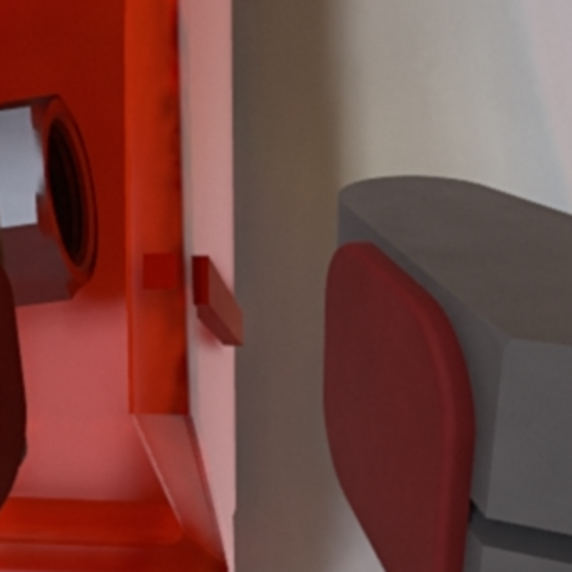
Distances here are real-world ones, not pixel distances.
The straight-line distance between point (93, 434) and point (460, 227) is one hundred eight millimetres.
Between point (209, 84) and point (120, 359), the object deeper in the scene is point (120, 359).
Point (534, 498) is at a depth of sixty-one millimetres.
